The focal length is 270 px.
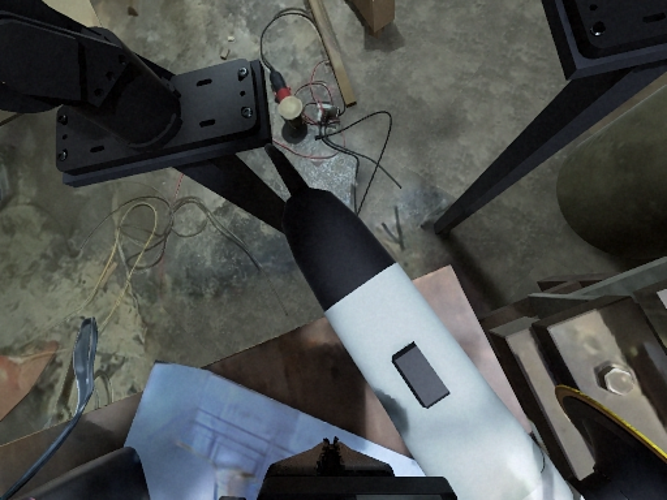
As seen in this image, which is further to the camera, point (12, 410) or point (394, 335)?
point (12, 410)

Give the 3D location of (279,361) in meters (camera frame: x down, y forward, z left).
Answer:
(0.089, 0.217, 0.043)

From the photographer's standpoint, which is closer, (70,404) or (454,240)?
(454,240)

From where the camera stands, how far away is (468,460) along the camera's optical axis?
0.433 ft

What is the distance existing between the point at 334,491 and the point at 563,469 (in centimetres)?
34.5

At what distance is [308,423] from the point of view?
0.206 metres

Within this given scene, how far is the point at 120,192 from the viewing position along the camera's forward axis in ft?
4.300

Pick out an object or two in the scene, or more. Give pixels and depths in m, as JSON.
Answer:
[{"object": "grey angle grinder", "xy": [379, 311], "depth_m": 0.152}, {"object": "batten", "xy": [315, 5], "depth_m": 1.238}]

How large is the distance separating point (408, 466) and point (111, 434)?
0.242 meters

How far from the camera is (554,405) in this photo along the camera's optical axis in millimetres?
279

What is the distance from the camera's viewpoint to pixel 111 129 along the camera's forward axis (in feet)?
0.709

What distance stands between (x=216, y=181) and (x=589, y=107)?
44.1 centimetres

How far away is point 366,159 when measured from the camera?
113.5cm

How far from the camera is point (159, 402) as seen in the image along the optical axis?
0.225m

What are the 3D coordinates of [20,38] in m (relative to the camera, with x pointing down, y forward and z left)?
(-0.102, 0.131, 0.150)

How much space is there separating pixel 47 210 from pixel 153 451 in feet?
5.772

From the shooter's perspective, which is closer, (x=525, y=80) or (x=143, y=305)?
(x=525, y=80)

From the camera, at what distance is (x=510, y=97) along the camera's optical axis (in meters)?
1.074
